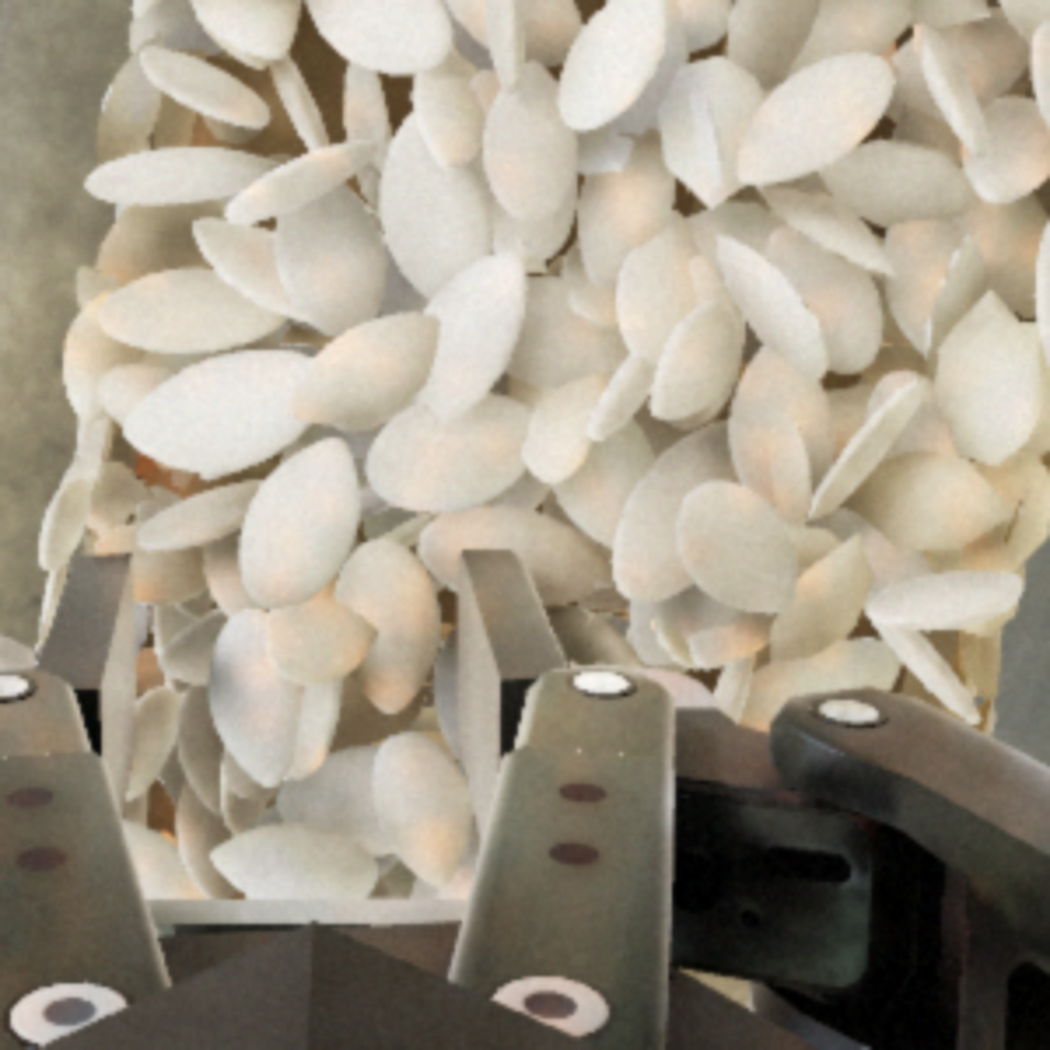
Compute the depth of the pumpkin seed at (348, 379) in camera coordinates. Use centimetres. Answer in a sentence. In this image, the depth of the pumpkin seed at (348, 379) is roughly 19.9 cm.
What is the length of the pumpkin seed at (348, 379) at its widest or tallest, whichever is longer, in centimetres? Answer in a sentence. A ruler laid along the pumpkin seed at (348, 379) would read about 1.7 cm.
